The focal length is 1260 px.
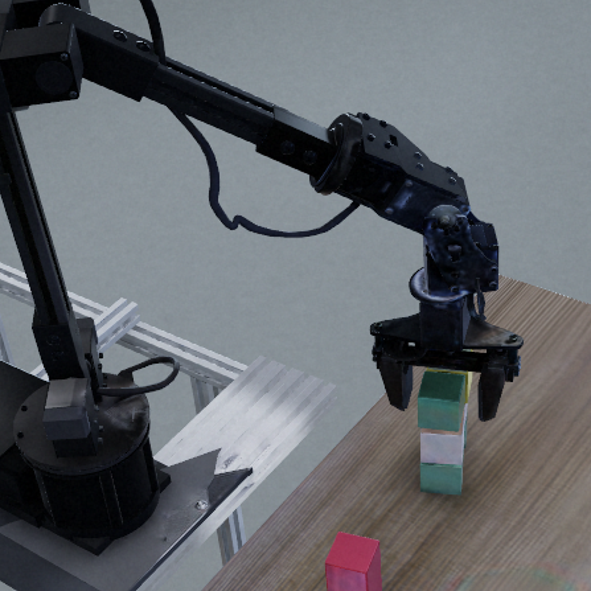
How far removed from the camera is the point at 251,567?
0.889 m

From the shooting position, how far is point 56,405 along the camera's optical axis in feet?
2.707

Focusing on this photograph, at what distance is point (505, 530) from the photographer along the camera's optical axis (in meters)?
0.901

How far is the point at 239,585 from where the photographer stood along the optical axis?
0.878 m

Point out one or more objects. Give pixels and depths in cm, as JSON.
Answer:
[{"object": "red block", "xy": [362, 554], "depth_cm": 81.4}, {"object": "green block", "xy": [434, 410], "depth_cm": 89.0}]

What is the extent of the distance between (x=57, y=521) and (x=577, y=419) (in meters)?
0.405

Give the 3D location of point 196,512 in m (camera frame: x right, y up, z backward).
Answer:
(-0.073, -0.160, -0.920)

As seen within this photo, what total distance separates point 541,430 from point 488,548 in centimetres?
12.7

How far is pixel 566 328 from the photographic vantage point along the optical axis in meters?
1.072

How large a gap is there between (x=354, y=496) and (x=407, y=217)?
25.4 cm

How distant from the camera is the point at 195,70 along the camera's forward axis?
2.420 ft

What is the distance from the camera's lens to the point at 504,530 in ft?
2.956

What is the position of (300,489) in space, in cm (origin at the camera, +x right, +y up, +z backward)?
(0.4, -14.7, -94.7)

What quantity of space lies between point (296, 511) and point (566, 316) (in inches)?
12.16

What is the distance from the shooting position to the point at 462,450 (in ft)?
2.967
